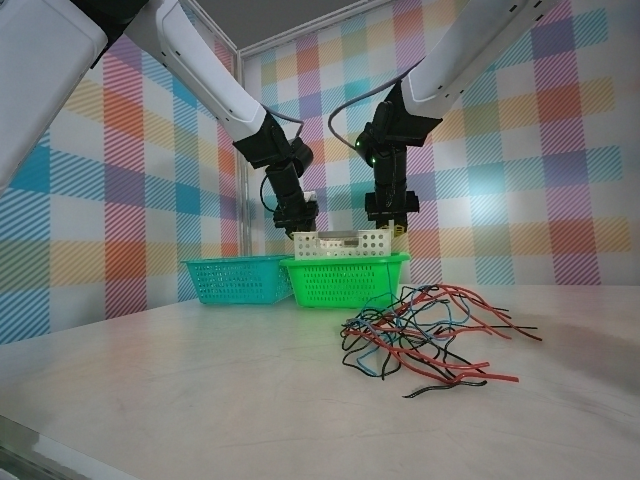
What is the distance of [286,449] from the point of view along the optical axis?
145 mm

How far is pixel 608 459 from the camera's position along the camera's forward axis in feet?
0.422

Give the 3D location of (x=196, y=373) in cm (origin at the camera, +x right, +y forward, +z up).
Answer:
(-12.4, 24.5, -13.4)

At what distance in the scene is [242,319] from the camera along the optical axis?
0.437 m

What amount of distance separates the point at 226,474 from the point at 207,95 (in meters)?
0.415

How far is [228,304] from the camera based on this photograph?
1.883 feet

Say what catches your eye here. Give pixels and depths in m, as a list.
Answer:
- white plastic basket (386, 242): 0.464 m
- red cable (481, 364): 0.202 m
- teal plastic basket (266, 267): 0.520 m
- green plastic basket (322, 294): 0.476 m

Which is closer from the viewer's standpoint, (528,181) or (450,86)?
(450,86)

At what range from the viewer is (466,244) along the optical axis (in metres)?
0.711

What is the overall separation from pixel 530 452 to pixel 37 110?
41.5 centimetres

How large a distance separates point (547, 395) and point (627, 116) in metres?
0.826

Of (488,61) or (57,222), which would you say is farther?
(57,222)

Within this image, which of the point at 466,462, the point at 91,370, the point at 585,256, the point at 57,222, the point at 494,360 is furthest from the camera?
the point at 585,256

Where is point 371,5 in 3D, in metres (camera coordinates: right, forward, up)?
(0.167, 0.794, 0.761)

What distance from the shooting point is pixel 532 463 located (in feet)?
0.421

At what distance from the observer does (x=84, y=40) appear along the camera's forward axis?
0.221 meters

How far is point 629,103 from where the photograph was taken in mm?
596

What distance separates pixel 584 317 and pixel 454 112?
2.032 ft
